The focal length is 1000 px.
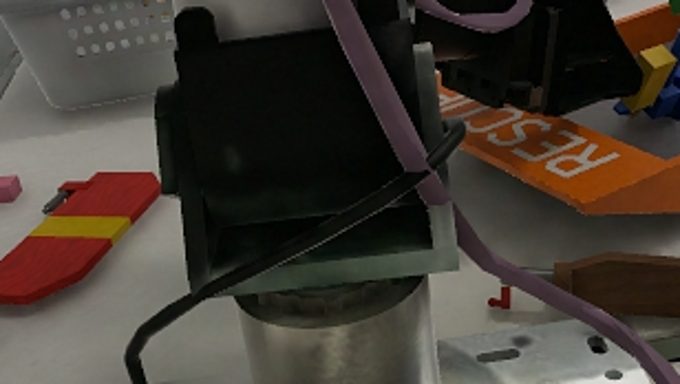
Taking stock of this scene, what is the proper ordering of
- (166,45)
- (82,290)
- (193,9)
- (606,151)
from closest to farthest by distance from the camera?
(193,9) → (606,151) → (82,290) → (166,45)

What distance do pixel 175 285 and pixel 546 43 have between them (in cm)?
22.1

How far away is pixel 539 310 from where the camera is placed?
453 millimetres

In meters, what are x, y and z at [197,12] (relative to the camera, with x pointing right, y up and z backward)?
(-0.039, 0.049, -0.270)

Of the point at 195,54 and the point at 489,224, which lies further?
the point at 489,224

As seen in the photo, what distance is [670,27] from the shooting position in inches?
27.10

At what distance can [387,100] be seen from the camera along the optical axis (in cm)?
26.7

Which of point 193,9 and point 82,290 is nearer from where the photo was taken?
point 193,9

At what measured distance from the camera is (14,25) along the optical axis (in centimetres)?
72.1

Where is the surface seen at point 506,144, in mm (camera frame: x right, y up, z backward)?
(85, 24, -511)

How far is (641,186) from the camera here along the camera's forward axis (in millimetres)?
462

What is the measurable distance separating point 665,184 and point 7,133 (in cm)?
49.1

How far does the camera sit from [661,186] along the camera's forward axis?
1.536 feet

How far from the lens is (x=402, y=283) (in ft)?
1.001

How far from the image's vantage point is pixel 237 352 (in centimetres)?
45.5

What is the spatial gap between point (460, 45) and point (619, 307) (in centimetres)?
13.9

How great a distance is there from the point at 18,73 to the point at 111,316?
1.470 ft
